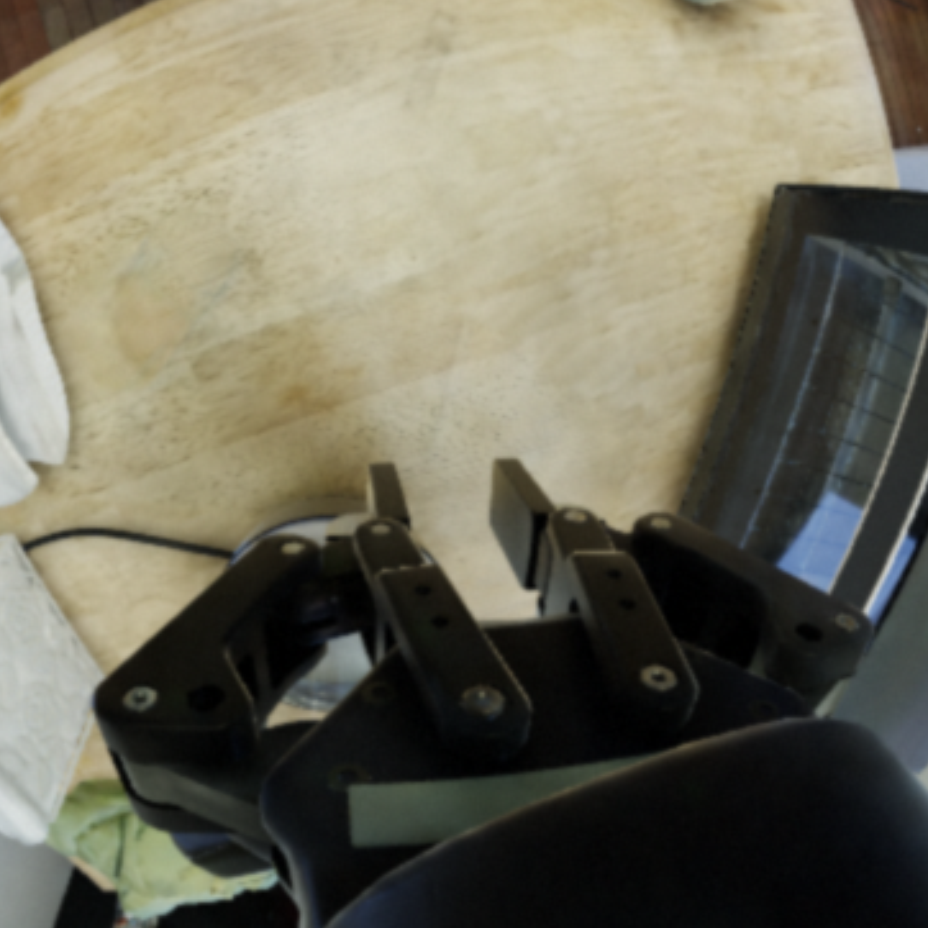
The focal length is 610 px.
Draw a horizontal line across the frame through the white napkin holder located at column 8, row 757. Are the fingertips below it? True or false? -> False.
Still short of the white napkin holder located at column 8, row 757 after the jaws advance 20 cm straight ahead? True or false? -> False.
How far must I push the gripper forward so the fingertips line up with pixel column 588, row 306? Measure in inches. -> I'd say 8.5 in.
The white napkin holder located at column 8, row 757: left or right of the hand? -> For the white napkin holder located at column 8, row 757, it's left.
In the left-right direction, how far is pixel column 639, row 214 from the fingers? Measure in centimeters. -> Should be 17.0 cm to the right.
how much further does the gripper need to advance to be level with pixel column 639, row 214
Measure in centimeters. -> 21.6 cm forward.
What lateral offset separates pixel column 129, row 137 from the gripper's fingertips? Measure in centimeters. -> About 15.7 cm to the left.
